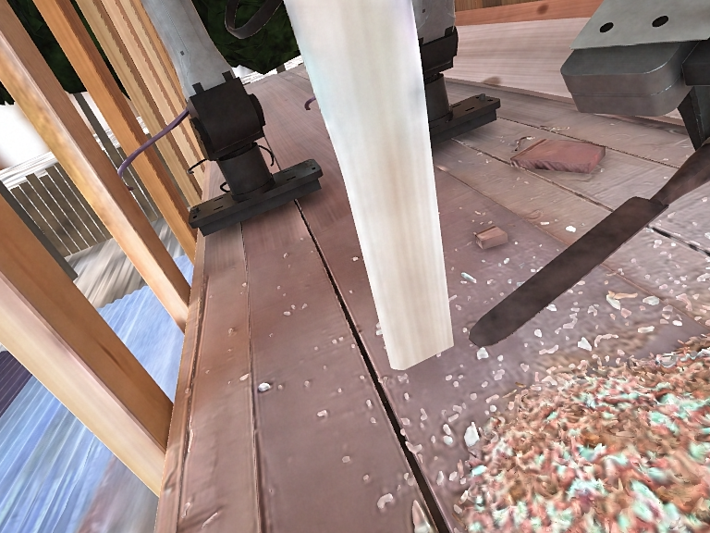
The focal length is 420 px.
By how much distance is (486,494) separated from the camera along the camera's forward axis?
0.725ft

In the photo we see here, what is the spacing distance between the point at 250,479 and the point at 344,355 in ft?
0.359

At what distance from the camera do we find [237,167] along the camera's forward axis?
1.839 feet

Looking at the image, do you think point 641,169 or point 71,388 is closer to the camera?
point 71,388

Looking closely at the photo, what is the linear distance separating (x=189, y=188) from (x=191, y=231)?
0.649 feet

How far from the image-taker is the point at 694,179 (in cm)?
20.7

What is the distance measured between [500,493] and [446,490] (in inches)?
1.11

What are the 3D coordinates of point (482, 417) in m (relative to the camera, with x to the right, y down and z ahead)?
(0.077, 0.092, 0.259)

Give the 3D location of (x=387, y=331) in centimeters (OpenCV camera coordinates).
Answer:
(1.9, 3.8, 24.7)

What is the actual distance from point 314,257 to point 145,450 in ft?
0.815

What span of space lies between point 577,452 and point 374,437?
0.112 metres

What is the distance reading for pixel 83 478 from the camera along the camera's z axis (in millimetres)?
1073

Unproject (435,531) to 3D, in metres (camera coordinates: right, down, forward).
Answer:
(0.040, 0.133, 0.213)

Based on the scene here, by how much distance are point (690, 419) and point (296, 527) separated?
0.209 meters

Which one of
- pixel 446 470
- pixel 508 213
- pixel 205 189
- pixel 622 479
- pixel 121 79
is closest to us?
pixel 622 479

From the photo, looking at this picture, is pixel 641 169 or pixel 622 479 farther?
pixel 641 169

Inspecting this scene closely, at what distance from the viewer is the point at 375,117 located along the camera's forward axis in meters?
0.179

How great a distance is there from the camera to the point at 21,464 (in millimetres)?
1432

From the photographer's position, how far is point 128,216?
43.1 centimetres

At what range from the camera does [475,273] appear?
37.2 cm

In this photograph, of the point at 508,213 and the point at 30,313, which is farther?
the point at 508,213

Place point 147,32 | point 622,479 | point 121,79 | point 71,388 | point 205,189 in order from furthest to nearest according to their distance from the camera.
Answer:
point 147,32 > point 205,189 > point 121,79 > point 71,388 > point 622,479

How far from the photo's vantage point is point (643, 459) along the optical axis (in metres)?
0.201
